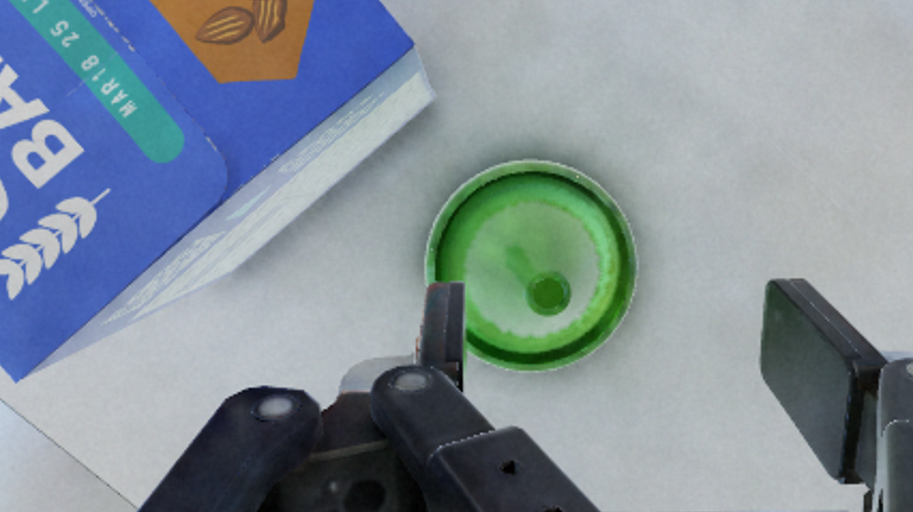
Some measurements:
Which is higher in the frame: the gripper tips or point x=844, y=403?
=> The gripper tips are higher in the frame.
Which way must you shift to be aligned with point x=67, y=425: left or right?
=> Left!
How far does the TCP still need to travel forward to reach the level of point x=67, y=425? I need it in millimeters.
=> 95 millimeters.
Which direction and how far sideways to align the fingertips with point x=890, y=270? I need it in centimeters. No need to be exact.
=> I'd say 11 centimeters right.
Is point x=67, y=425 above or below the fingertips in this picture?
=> Point x=67, y=425 appears below the fingertips in the picture.
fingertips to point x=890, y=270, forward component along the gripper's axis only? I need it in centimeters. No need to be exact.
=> 11 centimeters from the fingertips.
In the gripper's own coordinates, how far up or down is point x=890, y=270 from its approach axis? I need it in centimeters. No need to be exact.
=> Shift 3 centimeters down.
